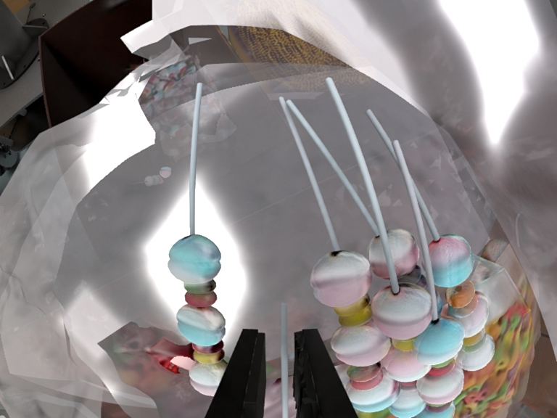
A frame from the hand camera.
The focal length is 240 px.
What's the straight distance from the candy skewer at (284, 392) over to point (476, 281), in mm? 161
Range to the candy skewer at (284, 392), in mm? 105
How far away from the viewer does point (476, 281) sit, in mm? 139
